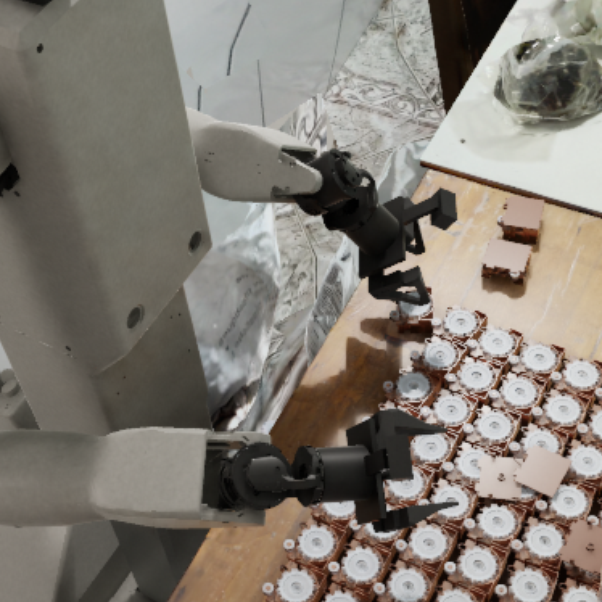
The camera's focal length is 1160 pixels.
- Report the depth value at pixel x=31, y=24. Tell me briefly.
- About 0.92 m from the camera.
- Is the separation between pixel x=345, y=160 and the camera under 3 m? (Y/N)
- Y
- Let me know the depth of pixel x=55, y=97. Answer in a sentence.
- Pixel x=55, y=97 sits about 0.97 m away.
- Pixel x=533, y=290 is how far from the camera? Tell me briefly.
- Estimated at 1.59 m.
